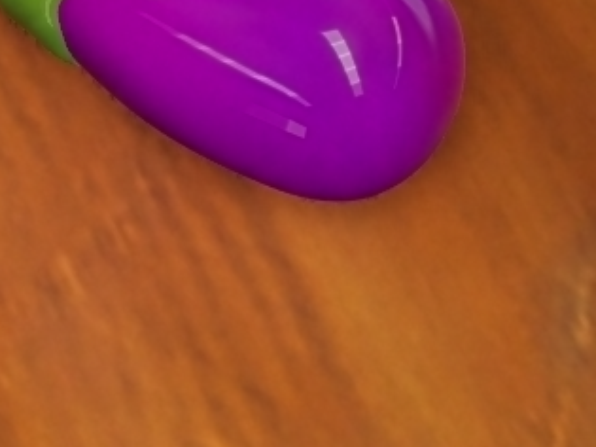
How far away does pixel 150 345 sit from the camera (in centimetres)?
51.0

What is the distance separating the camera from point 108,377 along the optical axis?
507mm

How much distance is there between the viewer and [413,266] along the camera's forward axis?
1.696ft

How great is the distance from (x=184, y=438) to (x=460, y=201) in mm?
56

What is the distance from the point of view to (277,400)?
50.7cm

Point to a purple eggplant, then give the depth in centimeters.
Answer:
[337, 69], 50.8 centimeters

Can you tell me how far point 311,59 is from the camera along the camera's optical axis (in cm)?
50.8

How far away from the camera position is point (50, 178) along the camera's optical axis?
522 millimetres

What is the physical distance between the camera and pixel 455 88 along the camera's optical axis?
52.1cm

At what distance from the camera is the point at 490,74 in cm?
53.2

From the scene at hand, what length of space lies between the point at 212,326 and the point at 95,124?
0.124ft

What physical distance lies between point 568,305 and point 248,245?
4.8 centimetres

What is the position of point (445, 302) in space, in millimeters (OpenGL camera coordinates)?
(22, -11, -515)

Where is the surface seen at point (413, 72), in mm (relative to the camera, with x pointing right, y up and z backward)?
(17, 22, -511)
